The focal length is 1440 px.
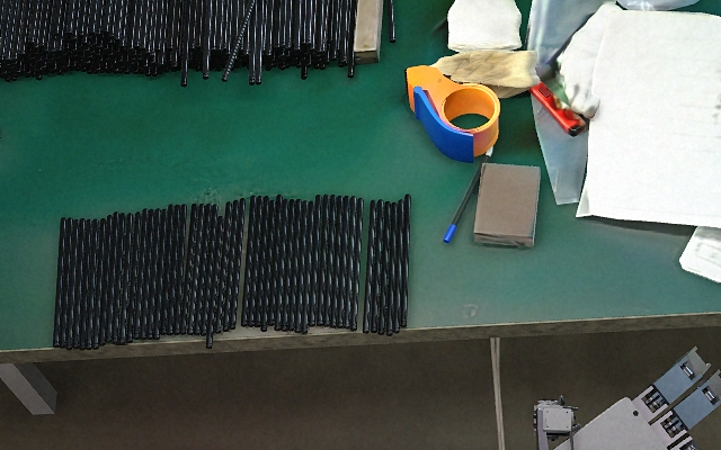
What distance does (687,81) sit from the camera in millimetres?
1743

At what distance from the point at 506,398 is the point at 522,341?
0.345ft

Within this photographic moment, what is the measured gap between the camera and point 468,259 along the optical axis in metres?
1.687

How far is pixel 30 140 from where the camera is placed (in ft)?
6.054

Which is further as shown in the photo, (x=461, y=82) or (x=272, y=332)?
(x=461, y=82)

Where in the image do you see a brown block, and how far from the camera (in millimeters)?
(508,226), 1671 millimeters

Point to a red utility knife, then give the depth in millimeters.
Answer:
(545,99), 1761 millimeters

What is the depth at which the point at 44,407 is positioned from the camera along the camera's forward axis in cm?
240.3

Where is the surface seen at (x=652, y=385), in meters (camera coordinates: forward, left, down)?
(1.369, -0.278, 0.153)

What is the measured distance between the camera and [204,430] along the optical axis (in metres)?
2.380

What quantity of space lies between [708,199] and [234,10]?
2.110 ft

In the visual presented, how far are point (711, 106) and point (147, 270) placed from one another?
703 millimetres

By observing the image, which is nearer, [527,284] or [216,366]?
[527,284]

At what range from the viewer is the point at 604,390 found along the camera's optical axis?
2.328 meters

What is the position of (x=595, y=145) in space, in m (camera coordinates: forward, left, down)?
(1.727, -0.282, -0.095)

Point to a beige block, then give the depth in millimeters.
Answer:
[371, 34], 1821 millimeters

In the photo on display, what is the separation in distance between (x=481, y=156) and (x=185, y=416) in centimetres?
87.8

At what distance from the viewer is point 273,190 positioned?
69.47 inches

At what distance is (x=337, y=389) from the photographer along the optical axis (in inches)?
93.93

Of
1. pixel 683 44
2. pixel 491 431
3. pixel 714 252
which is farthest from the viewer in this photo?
pixel 491 431

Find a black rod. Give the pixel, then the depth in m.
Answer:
(208, 16), 1.823 m
